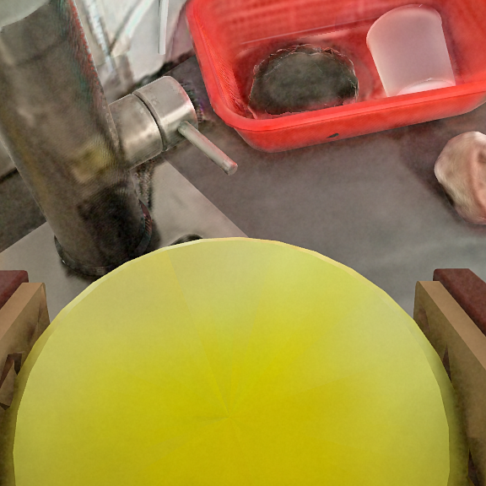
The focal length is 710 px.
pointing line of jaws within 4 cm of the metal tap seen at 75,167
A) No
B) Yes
A
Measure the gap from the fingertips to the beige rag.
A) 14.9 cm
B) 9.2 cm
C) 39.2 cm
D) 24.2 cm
C
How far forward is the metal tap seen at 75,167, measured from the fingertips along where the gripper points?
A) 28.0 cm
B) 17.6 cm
A
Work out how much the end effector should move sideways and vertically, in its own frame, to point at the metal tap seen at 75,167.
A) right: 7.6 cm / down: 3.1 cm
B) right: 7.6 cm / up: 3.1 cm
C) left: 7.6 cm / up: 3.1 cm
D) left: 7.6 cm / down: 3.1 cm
D
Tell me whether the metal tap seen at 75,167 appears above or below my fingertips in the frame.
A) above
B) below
A
